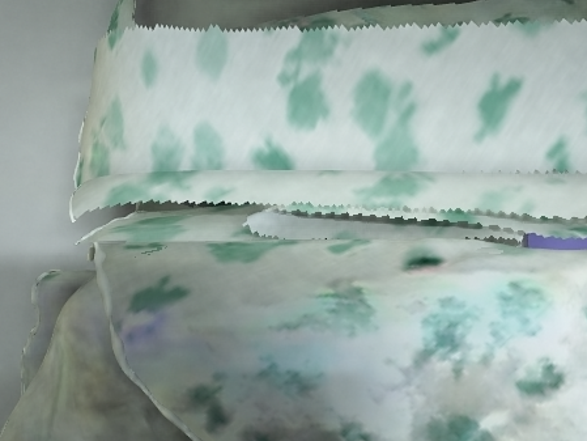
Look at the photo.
closest to lens, point (334,168) or point (249,353):
point (249,353)
closest to lens, point (565,309) or point (235,190):
point (565,309)
closest to lens, point (246,160) or point (103,285):
point (103,285)
measured depth of point (341,191):
0.15 meters
Euclidean point (565,309)–point (334,168):
0.06 meters
distance between point (249,353) and point (103,285):
0.03 meters
